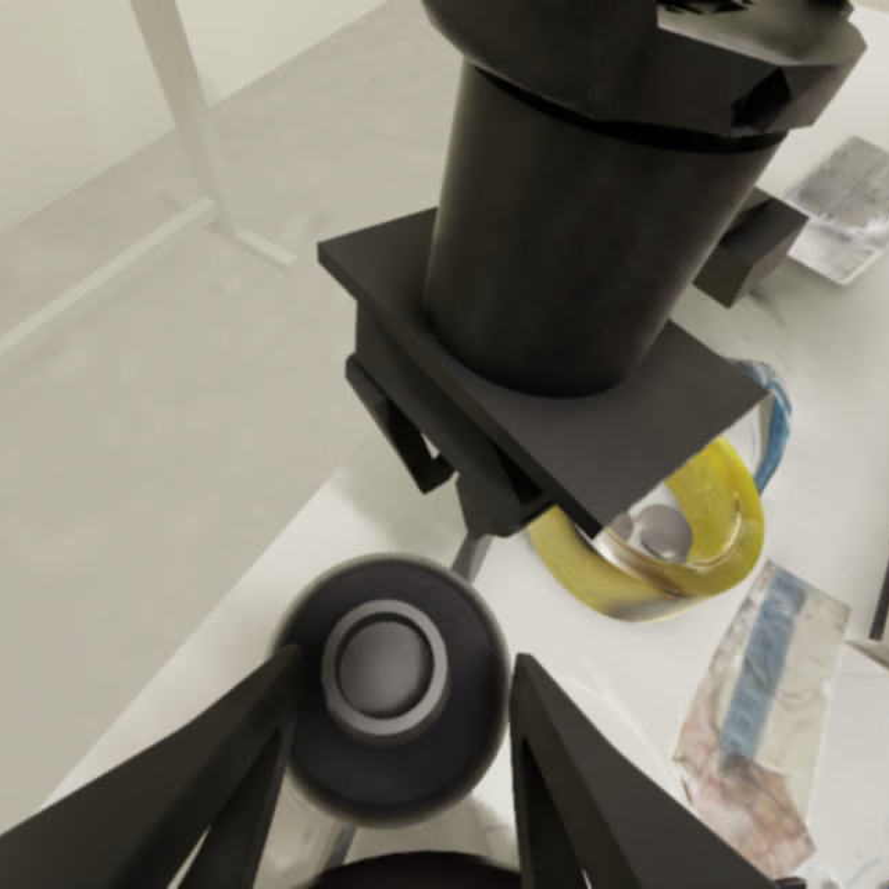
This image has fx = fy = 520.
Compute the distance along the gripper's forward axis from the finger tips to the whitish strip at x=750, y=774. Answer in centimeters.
7.5 cm.
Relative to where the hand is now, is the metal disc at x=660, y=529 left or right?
Right.
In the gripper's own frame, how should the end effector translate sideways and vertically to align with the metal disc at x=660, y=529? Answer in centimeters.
11.5 cm to the right, then 4.9 cm down.
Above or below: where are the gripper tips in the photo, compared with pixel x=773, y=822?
Above.
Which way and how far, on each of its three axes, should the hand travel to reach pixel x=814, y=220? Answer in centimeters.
24.5 cm to the right, then 10.0 cm up, then 30.0 cm forward.
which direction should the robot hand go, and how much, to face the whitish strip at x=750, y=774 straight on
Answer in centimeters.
13.3 cm to the right, then 11.8 cm down.
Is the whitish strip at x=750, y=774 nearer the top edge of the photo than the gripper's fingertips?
No.
